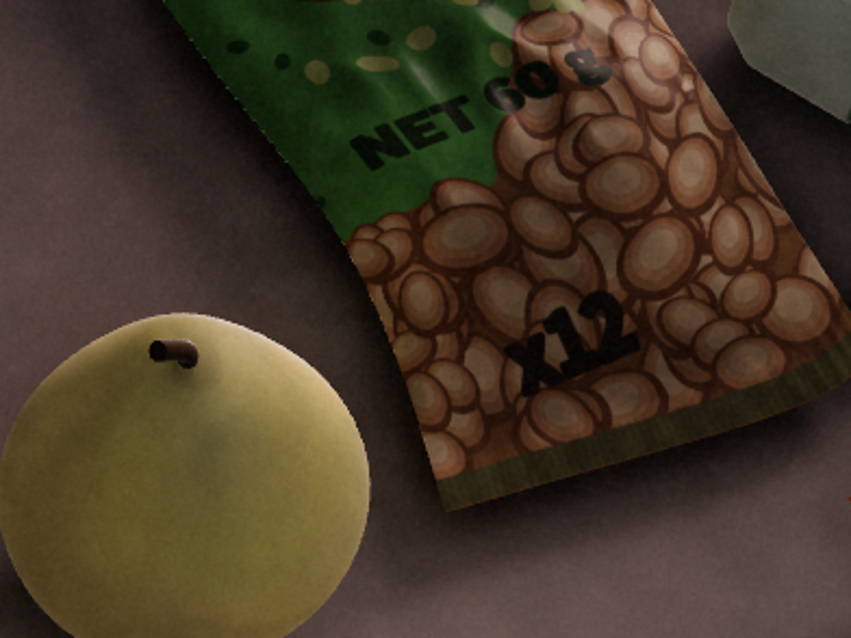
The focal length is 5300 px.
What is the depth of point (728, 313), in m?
1.110
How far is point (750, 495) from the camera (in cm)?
110.8
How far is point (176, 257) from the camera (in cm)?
112.4
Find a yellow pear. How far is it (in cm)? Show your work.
Location: (216, 513)
Opposite edges: (54, 621), (310, 365)
Span in the image = √((310 − 54)² + (621 − 365)²) = 362 px
True span ≈ 7.2 cm
Depth = focal length × true span ÷ span in the image = 5300 × 7.2 ÷ 362 = 105.4 cm
